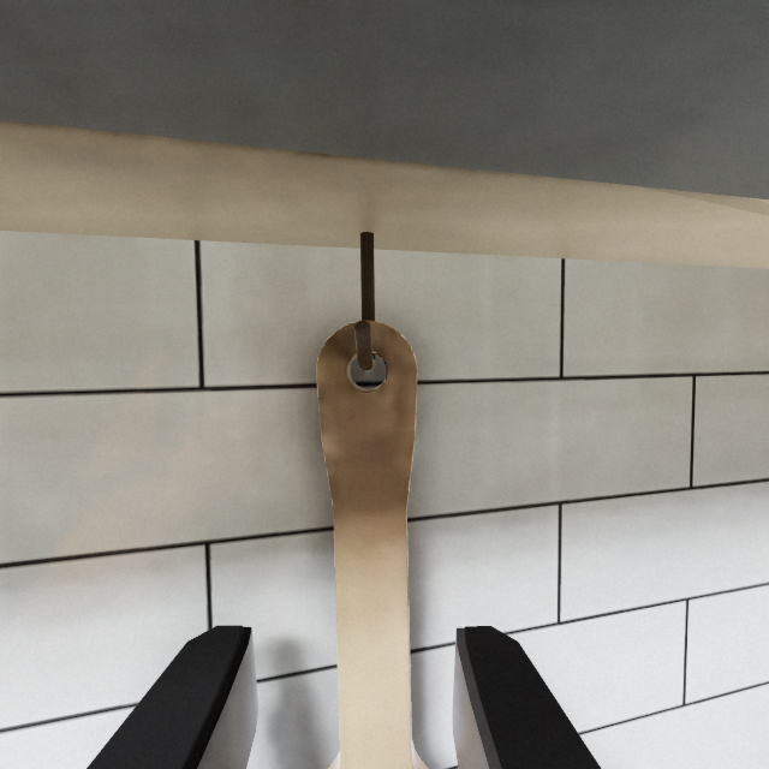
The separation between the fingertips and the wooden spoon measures 4cm.
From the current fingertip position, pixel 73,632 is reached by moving 6cm left, 0cm up and 1cm forward.
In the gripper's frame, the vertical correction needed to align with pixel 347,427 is 5cm up.
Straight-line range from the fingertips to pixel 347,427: 5cm.
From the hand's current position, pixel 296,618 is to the left.
